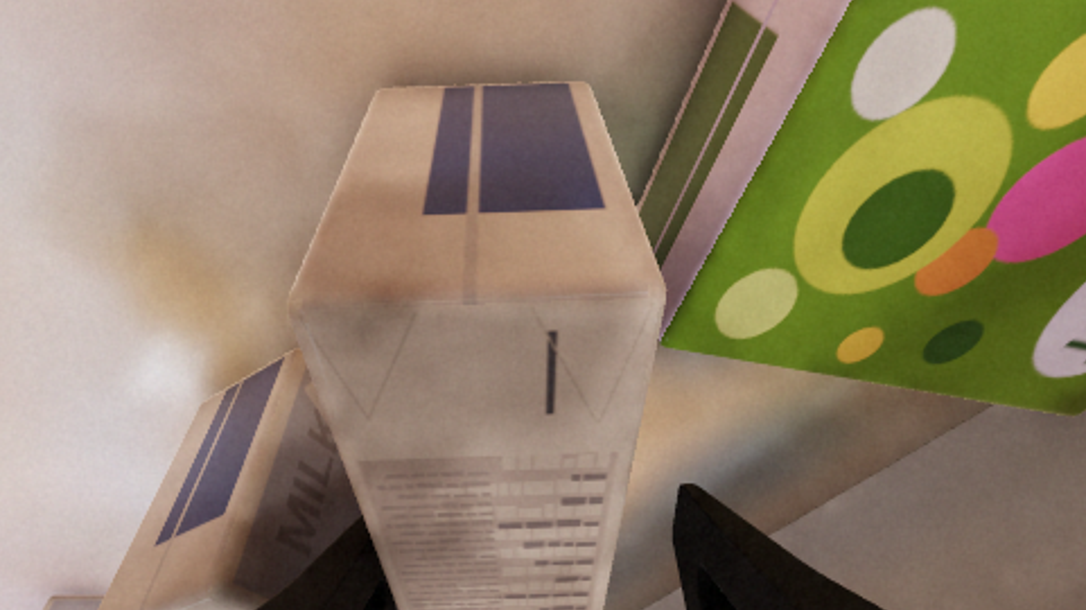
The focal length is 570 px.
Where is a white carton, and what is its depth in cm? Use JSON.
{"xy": [488, 233], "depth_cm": 6.4}
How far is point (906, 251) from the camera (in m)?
0.086
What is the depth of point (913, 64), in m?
0.068
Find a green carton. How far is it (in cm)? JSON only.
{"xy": [908, 199], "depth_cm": 8.0}
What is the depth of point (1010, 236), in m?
0.084
